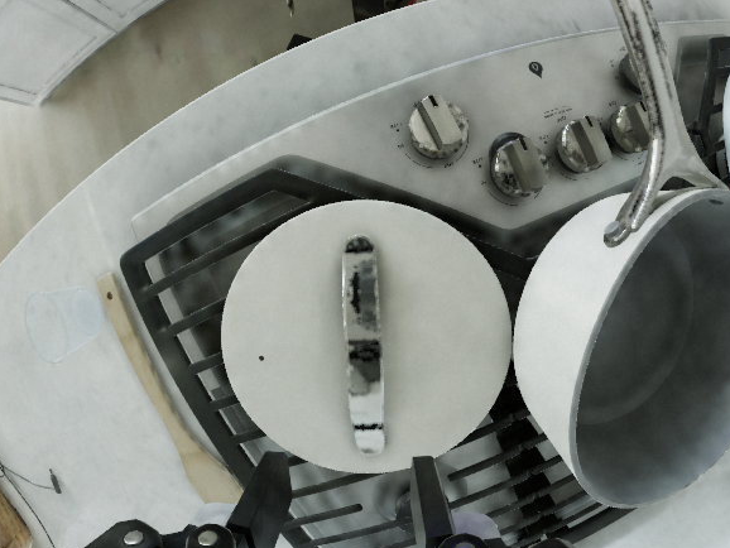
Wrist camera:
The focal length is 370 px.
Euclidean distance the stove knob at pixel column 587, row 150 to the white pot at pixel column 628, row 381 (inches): 7.7
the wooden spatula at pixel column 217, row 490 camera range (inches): 13.0
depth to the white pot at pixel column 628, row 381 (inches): 9.7
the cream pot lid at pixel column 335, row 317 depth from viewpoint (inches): 9.1
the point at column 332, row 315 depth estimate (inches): 9.1
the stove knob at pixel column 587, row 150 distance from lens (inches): 8.9
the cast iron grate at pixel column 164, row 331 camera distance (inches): 10.1
